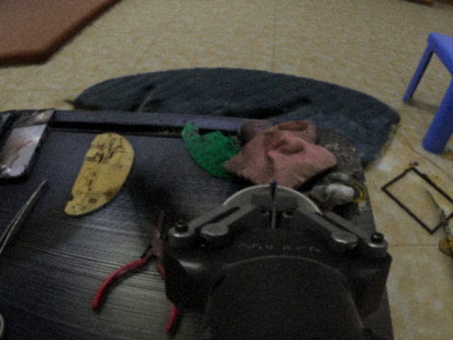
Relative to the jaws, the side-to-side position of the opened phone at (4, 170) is 35 centimeters left.
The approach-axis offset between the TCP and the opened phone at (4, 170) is 9 centimeters.
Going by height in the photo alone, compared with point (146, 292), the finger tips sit higher.
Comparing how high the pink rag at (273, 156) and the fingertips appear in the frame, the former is higher.
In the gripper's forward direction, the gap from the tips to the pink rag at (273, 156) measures 9 centimeters.
